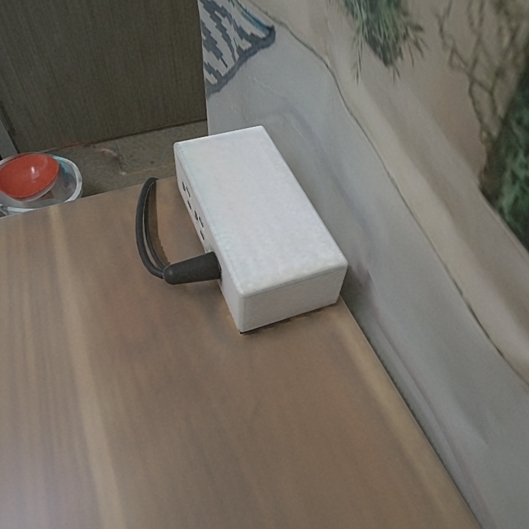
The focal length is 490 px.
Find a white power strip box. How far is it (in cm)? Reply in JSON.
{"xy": [231, 191], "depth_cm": 32.4}
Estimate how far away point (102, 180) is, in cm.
162.8
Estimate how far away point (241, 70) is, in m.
0.448
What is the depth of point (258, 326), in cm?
30.9
